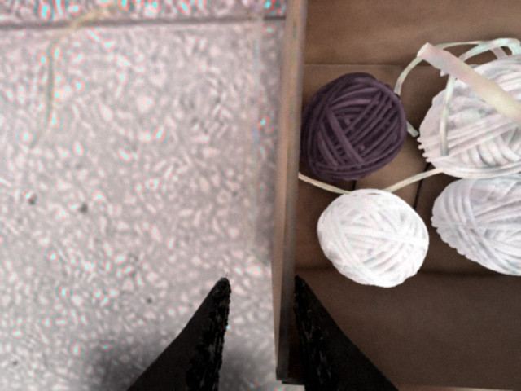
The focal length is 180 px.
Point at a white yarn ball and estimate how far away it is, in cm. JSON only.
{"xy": [387, 244], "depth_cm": 10.8}
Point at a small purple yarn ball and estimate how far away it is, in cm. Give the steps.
Pixel: (375, 126)
Edges: (353, 72), (353, 180)
Span in the image = 180 - 72 = 108 px
Actual span ~ 6.4 cm
Depth = focal length * actual span / span in the image = 180 * 6.4 / 108 = 10.7 cm
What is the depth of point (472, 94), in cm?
11.4
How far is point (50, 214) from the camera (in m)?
0.186
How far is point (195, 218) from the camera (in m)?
0.182
